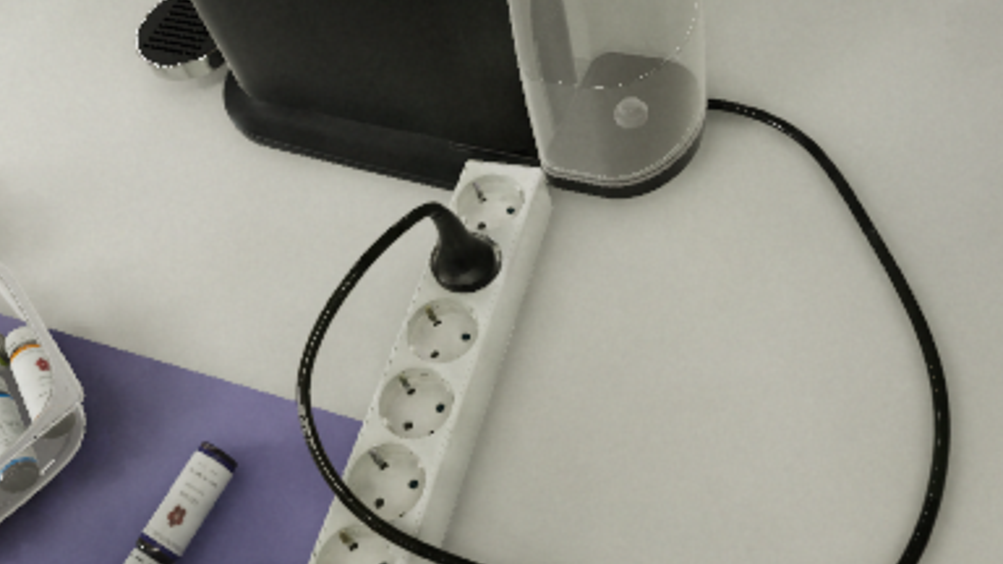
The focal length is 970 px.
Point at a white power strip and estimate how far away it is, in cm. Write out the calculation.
Position in the image: (429, 432)
Opposite edges: (402, 329), (501, 362)
Apparent size = sqrt((501 - 402)**2 + (362 - 329)**2) = 104 px
Physical size ~ 5.7 cm
Distance = focal length * physical size / apparent size = 970 * 5.7 / 104 = 53.2 cm
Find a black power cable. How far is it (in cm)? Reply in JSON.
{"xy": [419, 549], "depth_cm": 42.9}
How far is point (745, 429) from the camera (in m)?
0.467
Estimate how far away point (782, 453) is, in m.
0.455
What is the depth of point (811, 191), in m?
0.531
